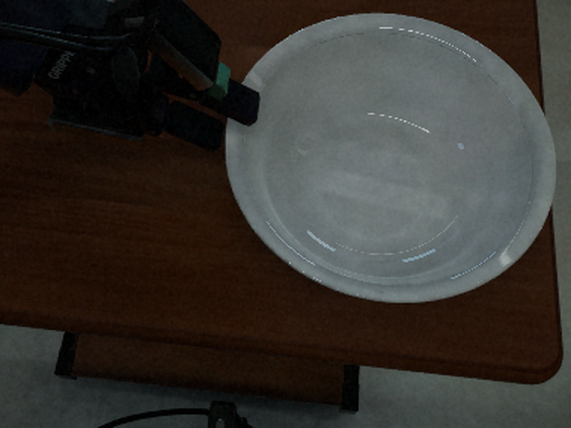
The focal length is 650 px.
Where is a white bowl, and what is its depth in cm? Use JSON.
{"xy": [381, 207], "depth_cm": 46.5}
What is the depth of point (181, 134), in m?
0.41
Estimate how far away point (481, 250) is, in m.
0.40
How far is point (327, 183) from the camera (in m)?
0.47
